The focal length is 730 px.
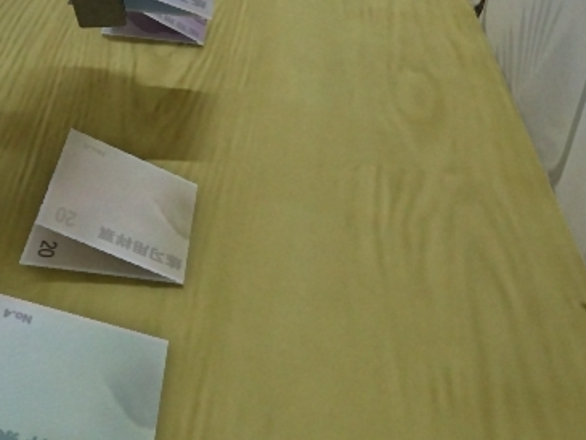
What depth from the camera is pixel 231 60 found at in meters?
0.46

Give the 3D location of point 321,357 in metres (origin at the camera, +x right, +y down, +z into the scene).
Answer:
(0.011, 0.056, 0.302)

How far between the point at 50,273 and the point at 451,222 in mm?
197

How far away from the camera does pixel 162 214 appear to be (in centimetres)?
33.5

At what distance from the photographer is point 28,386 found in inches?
9.83

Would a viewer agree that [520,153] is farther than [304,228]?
Yes

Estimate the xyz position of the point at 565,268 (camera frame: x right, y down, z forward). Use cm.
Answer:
(12.7, 2.3, 36.6)

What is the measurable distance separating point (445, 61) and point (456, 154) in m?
0.10

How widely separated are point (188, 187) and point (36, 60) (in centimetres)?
14.8

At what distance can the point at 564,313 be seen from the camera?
0.34 metres

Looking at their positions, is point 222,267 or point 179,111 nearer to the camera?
point 222,267

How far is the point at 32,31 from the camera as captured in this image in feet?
1.48

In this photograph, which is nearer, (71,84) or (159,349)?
(159,349)

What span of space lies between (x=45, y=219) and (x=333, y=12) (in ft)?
1.01

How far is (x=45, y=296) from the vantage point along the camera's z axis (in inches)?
11.74

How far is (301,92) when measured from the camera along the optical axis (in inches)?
17.50

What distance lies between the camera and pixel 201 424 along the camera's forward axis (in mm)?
269
